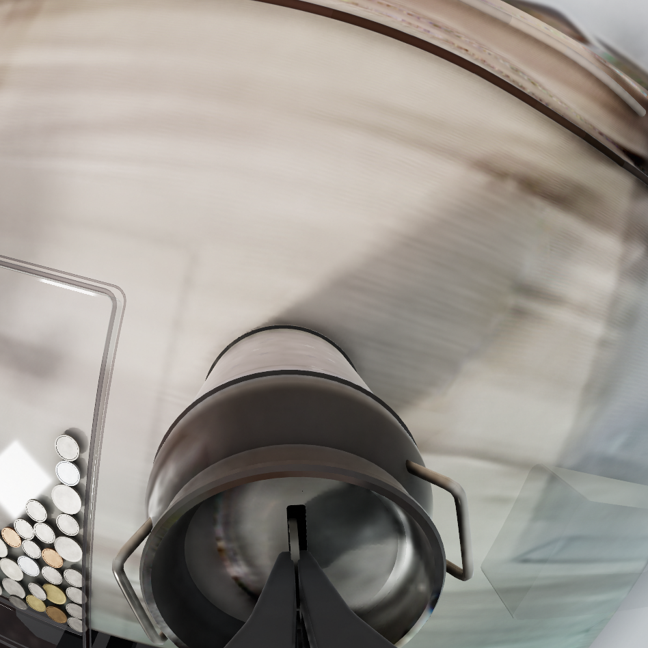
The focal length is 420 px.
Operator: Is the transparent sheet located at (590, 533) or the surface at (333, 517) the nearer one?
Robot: The surface at (333, 517)
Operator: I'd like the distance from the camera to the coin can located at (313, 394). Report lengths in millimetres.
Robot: 112 mm
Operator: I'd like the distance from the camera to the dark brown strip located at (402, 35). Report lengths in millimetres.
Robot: 204 mm
